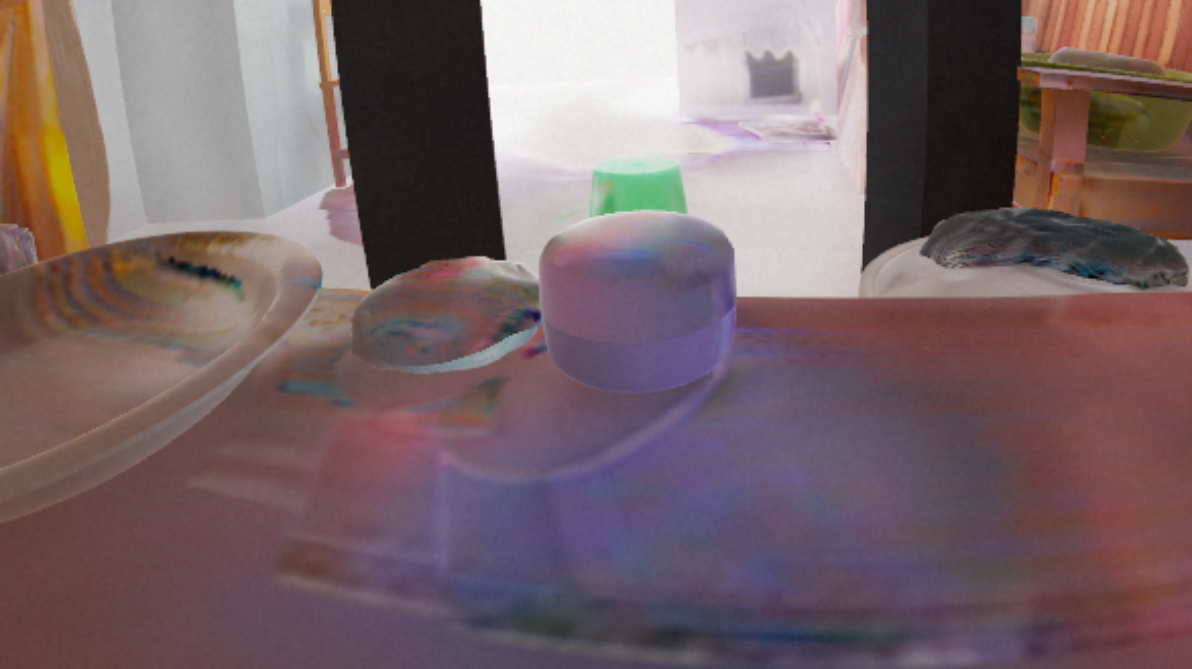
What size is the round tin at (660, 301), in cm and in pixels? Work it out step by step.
Real span ≈ 6.0 cm
Edge pixels: (539, 301), (735, 301)
Apparent span = 735 - 539 = 196 px
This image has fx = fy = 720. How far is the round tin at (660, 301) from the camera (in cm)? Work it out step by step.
Depth = focal length × real span / apparent span = 720 × 6.0 / 196 = 22.0 cm
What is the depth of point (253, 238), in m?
0.301
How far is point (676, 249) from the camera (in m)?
0.209
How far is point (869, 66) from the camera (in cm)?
84.1
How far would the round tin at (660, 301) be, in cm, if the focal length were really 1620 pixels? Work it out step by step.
Depth = focal length × real span / apparent span = 1620 × 6.0 / 196 = 49.6 cm
